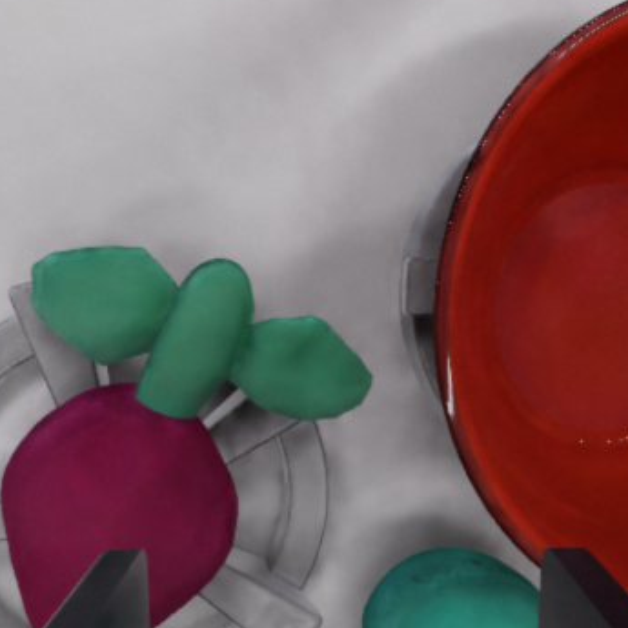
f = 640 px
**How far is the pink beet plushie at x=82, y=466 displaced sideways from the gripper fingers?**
58 millimeters left

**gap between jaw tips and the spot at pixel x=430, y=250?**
133 millimeters

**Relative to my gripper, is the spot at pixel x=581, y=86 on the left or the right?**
right

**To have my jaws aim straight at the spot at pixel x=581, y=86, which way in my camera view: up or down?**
up

